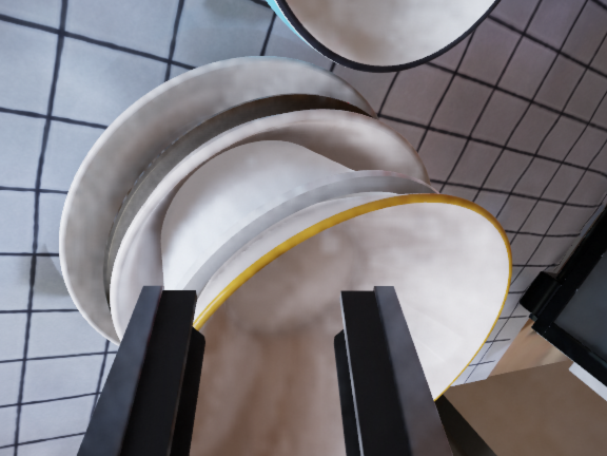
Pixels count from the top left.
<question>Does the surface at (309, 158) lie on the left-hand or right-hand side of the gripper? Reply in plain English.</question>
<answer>The surface at (309, 158)? right.</answer>
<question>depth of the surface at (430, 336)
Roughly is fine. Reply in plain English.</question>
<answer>It's roughly 22 cm from the lens.</answer>
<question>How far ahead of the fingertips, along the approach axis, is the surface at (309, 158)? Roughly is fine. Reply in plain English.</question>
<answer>10 cm forward.</answer>
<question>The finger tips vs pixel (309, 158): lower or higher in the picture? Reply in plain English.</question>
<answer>In the picture, the finger tips appear lower than pixel (309, 158).</answer>
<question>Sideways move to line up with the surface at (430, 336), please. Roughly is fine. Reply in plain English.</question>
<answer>8 cm right to line up with the surface at (430, 336).</answer>
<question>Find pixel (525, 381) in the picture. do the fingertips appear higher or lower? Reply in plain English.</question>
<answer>The fingertips are higher in the picture.</answer>
